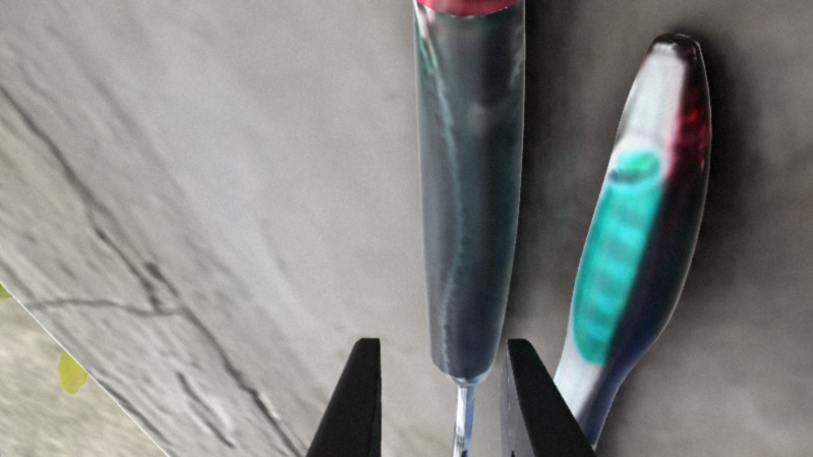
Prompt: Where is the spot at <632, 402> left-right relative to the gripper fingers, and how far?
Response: right 1.3 inches

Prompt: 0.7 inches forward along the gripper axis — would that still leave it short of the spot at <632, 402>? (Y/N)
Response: N

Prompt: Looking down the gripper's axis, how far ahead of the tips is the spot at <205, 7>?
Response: ~0.9 inches

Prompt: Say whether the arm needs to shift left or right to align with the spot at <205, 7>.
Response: left

